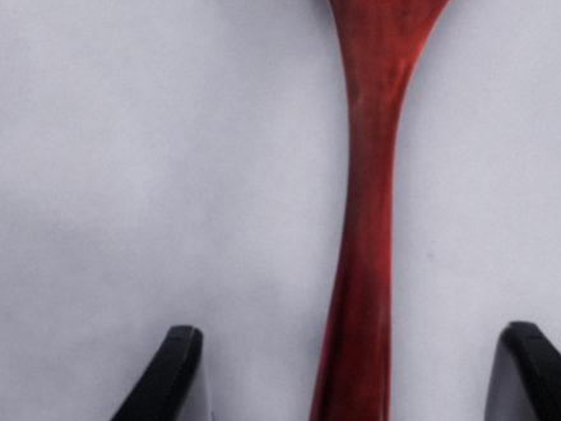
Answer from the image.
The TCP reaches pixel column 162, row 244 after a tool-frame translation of 0.036 metres to the left, 0.003 metres up and 0.030 metres forward.
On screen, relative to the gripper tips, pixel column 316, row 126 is higher.
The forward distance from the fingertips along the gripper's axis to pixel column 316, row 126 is 0.046 metres.
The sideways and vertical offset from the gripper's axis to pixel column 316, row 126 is 0.006 metres to the left and 0.020 metres up.
